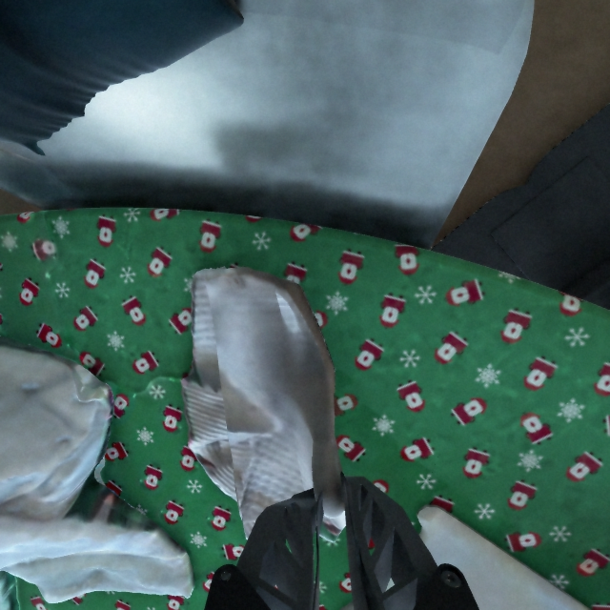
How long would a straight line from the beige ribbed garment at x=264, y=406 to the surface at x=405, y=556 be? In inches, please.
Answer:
3.9 in
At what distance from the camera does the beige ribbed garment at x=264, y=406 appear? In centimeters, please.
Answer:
18.6 cm
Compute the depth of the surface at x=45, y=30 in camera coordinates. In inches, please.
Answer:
4.4 in
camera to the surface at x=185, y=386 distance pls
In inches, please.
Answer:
9.5 in
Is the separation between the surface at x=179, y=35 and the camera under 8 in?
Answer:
yes
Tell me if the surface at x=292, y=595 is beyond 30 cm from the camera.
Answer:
no
